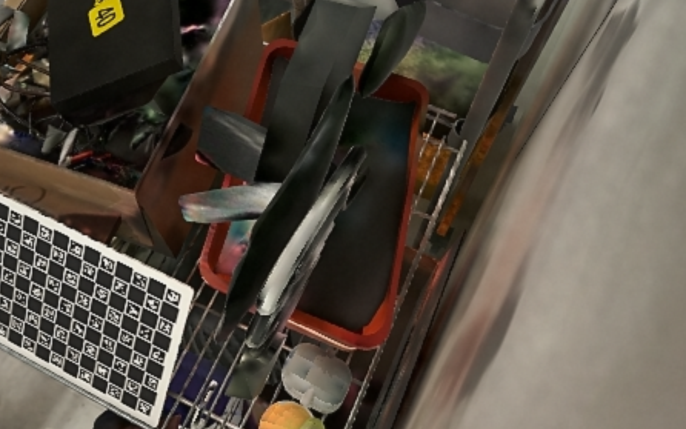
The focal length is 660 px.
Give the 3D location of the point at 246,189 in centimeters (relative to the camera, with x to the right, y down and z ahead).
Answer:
(-9.5, -2.4, 63.9)

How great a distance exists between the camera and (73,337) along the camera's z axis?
73.2 centimetres

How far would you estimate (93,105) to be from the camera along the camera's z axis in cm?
61.6

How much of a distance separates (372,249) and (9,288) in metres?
0.423

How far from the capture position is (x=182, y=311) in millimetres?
672

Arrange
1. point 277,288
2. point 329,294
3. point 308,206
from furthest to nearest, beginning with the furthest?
point 329,294, point 308,206, point 277,288

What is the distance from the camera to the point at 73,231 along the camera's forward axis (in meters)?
0.674

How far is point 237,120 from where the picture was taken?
61.7 centimetres

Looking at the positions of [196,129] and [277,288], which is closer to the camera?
[277,288]

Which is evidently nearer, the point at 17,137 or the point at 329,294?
the point at 329,294

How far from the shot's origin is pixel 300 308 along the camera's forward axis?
62.6cm

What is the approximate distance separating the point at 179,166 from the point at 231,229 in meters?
0.126

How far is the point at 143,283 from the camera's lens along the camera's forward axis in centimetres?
67.3

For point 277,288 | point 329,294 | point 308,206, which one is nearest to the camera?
point 277,288

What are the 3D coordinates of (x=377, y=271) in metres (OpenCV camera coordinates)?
(0.032, 0.054, 0.640)

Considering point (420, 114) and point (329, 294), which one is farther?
point (420, 114)

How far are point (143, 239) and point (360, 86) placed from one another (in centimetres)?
29.8

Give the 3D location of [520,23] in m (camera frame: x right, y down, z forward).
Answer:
(0.177, -0.192, 0.664)

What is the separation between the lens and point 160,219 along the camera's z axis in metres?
0.725

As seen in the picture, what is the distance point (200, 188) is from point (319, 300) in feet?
0.911

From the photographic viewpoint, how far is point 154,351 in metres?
0.704

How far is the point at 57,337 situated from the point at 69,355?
0.026 meters

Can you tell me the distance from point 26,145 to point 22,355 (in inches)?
10.14
